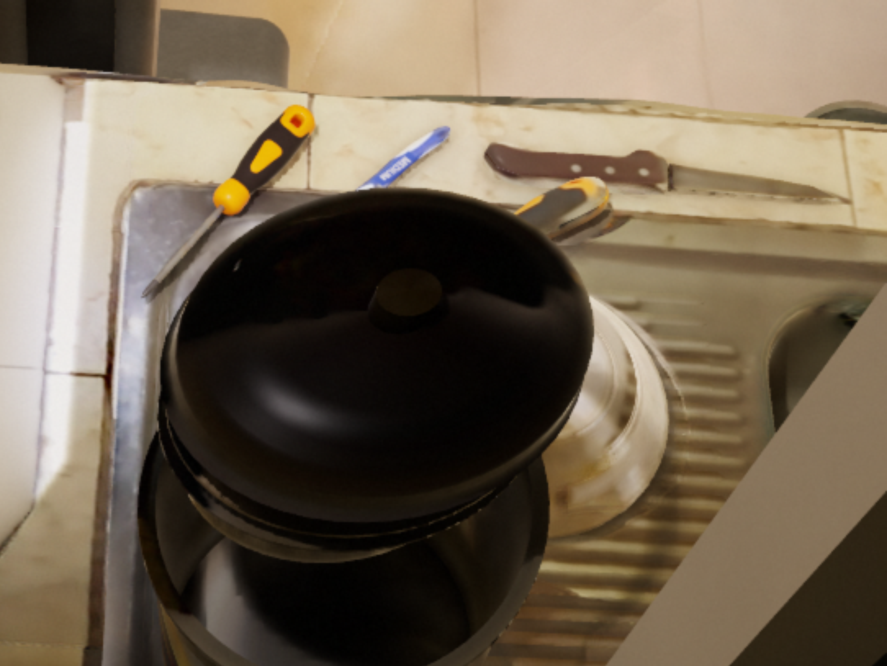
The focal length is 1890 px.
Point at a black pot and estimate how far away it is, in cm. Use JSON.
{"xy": [344, 336], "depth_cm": 93.9}
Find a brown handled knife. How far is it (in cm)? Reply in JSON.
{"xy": [513, 161], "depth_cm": 142.2}
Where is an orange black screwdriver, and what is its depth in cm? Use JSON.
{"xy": [301, 125], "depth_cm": 140.6}
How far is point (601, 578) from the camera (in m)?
1.292
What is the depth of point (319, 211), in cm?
98.7
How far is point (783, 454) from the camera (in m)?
0.528
